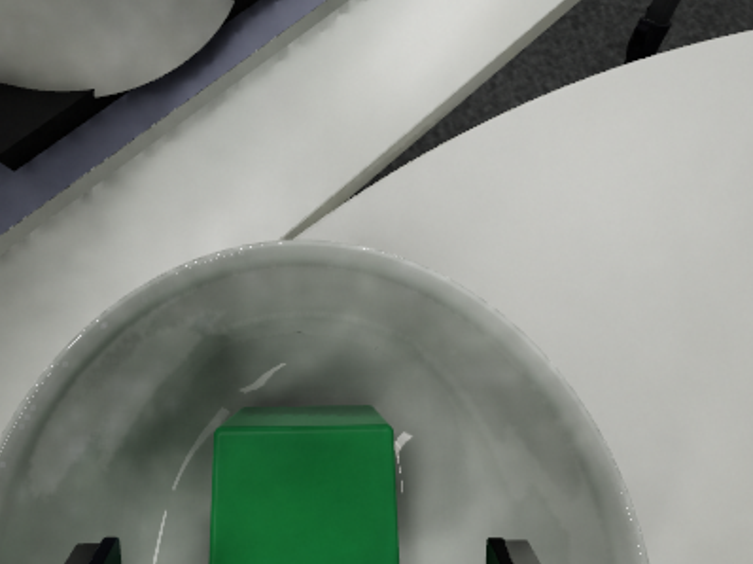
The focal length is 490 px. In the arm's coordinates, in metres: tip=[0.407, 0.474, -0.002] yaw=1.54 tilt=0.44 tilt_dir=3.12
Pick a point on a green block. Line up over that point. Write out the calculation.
Green block: pixel (282, 508)
Going straight down, the gripper lands at: (311, 507)
Offset right in the image ~ -0.007 m
Offset up in the image ~ 0.000 m
Image right, in the arm's axes = (cos(yaw), sin(yaw)) = (cos(1.54), sin(1.54)) = (0.031, 1.000)
Image up, in the arm's axes = (-sin(yaw), cos(yaw)) = (-1.000, 0.031)
Move = offset right * image right + offset up * image up = -0.007 * (0.031, 1.000) + 0.000 * (-1.000, 0.031) = (0.000, -0.007) m
Target = tip + move = (0.407, 0.474) + (0.000, -0.007) = (0.407, 0.467) m
Distance to move = sqrt(0.000**2 + (-0.007)**2) = 0.007 m
Lined up before the move (within 0.02 m)? 0.007 < 0.02, so yes
